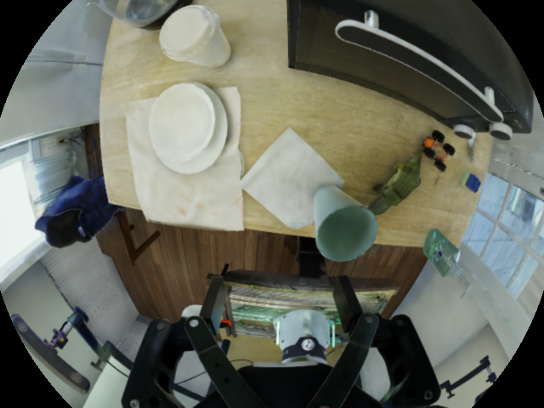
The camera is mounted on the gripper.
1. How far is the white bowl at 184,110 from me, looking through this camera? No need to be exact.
0.31 m
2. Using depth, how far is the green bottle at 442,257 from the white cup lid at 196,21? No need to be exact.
0.59 m
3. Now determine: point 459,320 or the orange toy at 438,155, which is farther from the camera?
point 459,320
